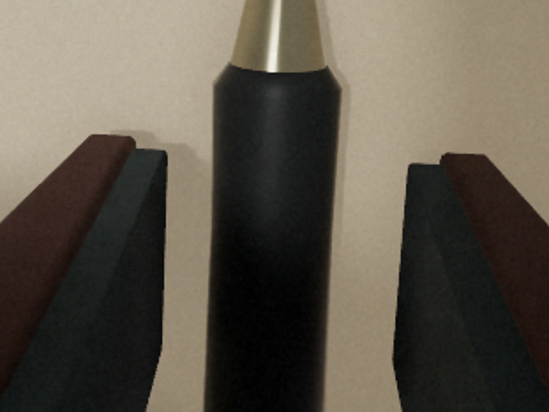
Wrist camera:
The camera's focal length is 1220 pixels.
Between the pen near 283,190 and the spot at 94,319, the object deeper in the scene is the pen near 283,190.
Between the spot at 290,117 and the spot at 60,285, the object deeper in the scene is the spot at 290,117.
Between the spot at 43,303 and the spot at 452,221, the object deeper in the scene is the spot at 452,221.
